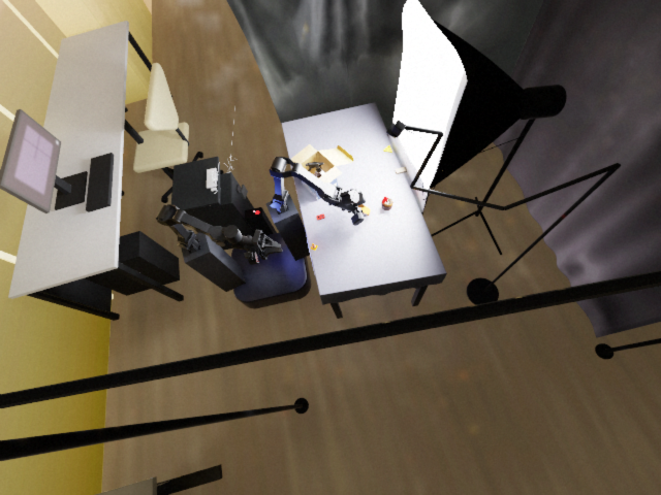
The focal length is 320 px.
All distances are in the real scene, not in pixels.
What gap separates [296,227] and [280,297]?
550 millimetres

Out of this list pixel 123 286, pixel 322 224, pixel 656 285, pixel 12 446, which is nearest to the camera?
pixel 656 285

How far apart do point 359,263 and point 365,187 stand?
1.445 ft

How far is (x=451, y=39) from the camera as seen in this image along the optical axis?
47.80 inches

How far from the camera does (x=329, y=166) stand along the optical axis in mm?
1630

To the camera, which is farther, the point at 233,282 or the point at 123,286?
the point at 123,286

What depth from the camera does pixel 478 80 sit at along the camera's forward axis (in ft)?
4.321

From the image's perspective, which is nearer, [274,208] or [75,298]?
[274,208]

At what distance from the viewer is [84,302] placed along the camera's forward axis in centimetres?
202.0

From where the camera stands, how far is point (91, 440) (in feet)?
1.589

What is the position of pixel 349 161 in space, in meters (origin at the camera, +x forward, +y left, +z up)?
(1.651, -0.100, 0.451)

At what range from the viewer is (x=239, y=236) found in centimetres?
124.0

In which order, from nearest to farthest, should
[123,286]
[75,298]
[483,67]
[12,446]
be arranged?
[12,446] < [483,67] < [75,298] < [123,286]

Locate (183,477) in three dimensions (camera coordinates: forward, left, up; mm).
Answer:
(1843, 859, -1347)

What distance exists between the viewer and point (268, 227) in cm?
225.1

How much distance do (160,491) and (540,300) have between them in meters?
2.231

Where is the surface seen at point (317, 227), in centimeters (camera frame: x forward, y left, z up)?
(161.9, 6.6, 10.3)

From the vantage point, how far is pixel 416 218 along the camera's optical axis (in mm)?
1573

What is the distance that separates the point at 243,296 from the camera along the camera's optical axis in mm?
2061

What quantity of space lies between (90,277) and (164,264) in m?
0.440

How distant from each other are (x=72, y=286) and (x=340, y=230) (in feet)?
5.677

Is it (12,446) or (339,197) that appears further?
(339,197)

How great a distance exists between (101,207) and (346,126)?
1.520m
